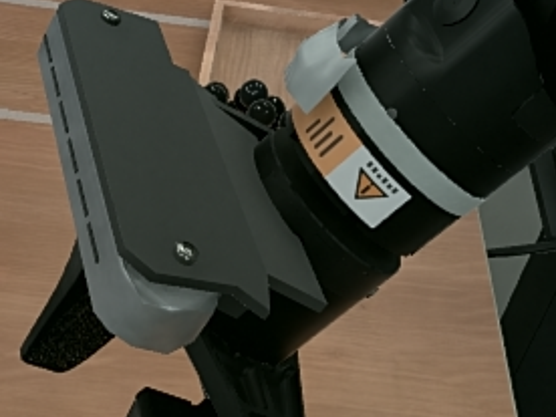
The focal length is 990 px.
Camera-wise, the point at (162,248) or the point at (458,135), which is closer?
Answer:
the point at (162,248)
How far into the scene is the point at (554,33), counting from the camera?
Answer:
246 mm
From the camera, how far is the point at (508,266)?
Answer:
1529 mm
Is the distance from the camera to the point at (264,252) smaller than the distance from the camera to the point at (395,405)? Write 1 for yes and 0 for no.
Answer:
1
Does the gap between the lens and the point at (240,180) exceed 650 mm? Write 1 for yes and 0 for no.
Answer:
0
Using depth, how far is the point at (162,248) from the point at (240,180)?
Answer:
51 mm
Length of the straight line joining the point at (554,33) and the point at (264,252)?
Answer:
89 mm
